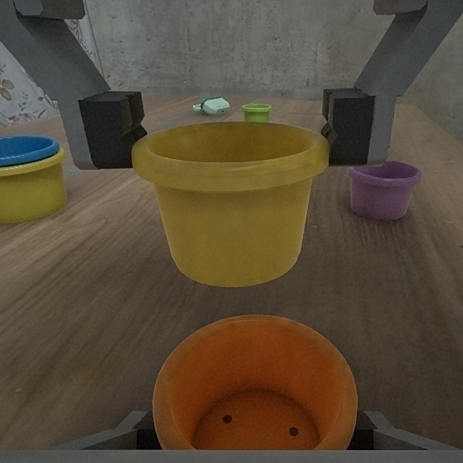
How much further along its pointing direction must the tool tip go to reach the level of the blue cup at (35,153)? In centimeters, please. 14.7 cm
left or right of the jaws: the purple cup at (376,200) right
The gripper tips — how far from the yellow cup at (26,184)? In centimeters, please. 26.0 cm
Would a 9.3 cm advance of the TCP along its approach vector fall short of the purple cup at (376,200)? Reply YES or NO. YES
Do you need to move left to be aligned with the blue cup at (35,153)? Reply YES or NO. YES
